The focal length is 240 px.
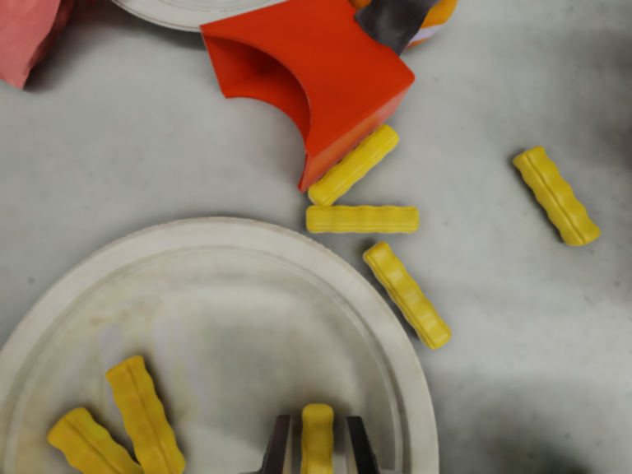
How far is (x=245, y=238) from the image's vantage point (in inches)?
3.99

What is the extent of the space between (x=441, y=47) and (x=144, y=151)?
17.3 cm

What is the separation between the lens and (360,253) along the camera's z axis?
122 millimetres

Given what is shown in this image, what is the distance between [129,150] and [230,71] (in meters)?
0.067

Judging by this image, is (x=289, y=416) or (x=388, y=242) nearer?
(x=289, y=416)

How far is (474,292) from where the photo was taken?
12.0cm

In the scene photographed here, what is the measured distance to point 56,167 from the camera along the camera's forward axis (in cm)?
12.6

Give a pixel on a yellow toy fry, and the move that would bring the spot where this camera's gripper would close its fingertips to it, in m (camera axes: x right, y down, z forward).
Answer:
[320,445], offset (0.000, -0.003, -0.005)

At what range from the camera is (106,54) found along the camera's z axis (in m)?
0.135

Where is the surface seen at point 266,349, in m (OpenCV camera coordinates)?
(-0.023, 0.052, 0.112)

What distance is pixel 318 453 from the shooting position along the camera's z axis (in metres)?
0.097

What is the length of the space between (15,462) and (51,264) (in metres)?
0.079

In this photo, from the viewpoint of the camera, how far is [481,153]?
0.425 ft

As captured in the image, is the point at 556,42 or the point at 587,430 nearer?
the point at 587,430

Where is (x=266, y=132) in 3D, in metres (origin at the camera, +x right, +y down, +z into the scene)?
(-0.027, -0.056, 0.130)

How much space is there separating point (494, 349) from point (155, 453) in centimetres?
15.4

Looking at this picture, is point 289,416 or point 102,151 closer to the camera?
point 289,416

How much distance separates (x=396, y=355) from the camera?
96 millimetres
